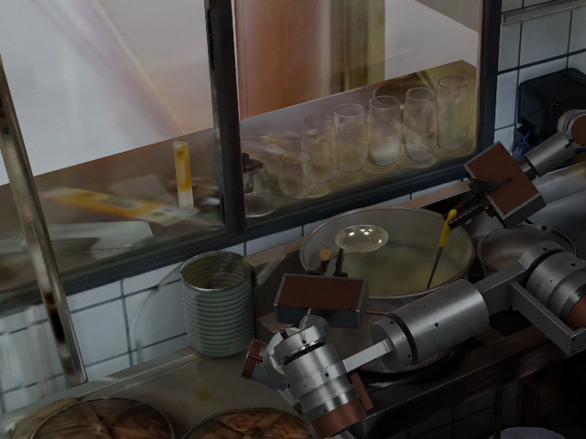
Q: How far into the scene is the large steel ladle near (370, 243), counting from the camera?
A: Approximately 8.2 ft.
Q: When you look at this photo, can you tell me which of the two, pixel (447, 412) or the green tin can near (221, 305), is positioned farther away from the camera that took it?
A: Pixel (447, 412).
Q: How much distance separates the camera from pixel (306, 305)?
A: Approximately 6.8 ft.
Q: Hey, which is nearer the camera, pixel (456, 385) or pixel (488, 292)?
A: Pixel (488, 292).
